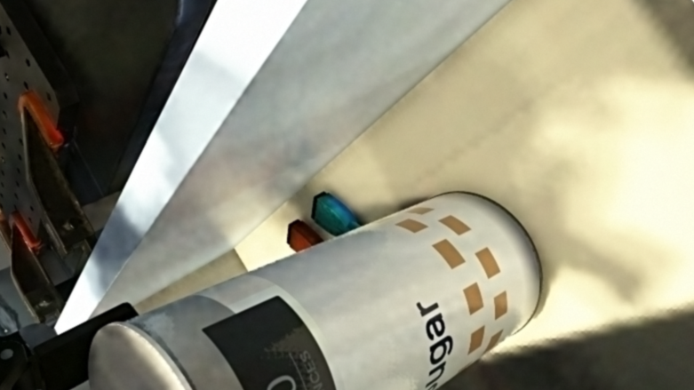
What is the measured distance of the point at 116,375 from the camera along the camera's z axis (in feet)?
0.65

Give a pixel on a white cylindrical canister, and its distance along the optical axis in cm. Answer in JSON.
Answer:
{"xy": [275, 386], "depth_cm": 18.9}

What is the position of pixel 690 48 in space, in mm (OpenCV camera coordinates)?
(108, -47, 224)

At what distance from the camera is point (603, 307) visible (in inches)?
11.30

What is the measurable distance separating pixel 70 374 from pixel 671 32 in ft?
0.75

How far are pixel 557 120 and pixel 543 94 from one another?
0.01 m

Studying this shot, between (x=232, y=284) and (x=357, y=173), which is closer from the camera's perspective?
(x=232, y=284)

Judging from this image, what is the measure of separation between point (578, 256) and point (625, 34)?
94 mm

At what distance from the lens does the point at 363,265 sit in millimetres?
239

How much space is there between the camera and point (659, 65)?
0.762ft

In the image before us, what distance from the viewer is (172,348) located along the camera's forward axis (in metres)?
0.18

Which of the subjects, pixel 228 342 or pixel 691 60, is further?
pixel 691 60

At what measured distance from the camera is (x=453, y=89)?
0.975 feet

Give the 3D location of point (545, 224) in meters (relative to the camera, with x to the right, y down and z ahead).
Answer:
(0.084, 0.013, 0.291)

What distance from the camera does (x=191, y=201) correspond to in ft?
0.78

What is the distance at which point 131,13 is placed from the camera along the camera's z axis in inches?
11.46

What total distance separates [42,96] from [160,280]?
137 mm

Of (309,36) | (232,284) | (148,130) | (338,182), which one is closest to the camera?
(309,36)
